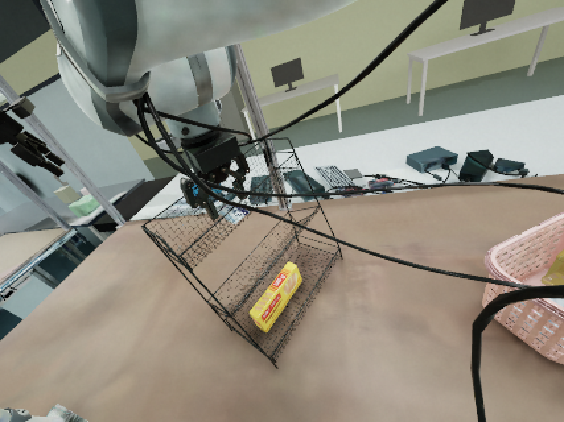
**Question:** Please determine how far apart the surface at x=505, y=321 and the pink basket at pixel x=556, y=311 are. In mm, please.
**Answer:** About 151 mm, straight-line.

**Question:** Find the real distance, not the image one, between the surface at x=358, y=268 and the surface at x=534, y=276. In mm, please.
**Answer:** It's about 399 mm.

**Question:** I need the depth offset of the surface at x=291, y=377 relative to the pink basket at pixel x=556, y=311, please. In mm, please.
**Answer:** Roughly 140 mm.

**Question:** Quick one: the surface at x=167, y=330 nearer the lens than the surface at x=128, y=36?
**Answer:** No.

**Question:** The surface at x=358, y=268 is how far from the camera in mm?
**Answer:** Around 739 mm.

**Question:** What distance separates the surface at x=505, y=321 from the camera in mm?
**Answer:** About 523 mm.

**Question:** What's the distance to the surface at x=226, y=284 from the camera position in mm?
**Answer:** About 811 mm.

